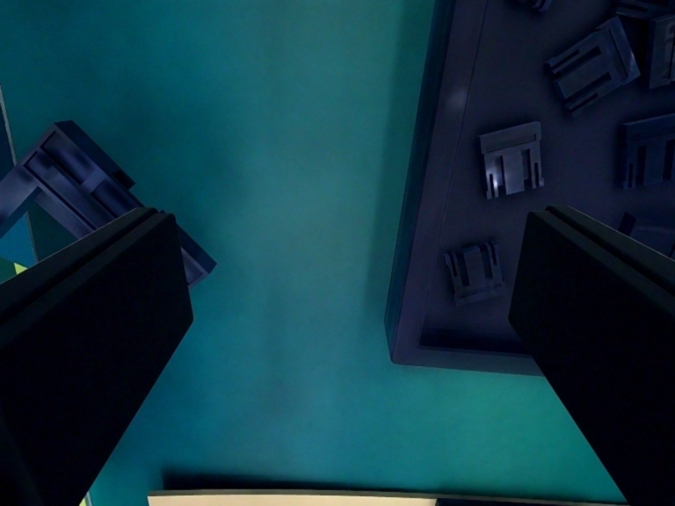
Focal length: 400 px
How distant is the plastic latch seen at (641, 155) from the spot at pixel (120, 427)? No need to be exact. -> ~16 centimeters
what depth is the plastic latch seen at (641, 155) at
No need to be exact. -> ~13 centimeters
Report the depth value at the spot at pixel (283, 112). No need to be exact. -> ~14 centimeters
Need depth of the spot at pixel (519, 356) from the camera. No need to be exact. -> ~15 centimeters
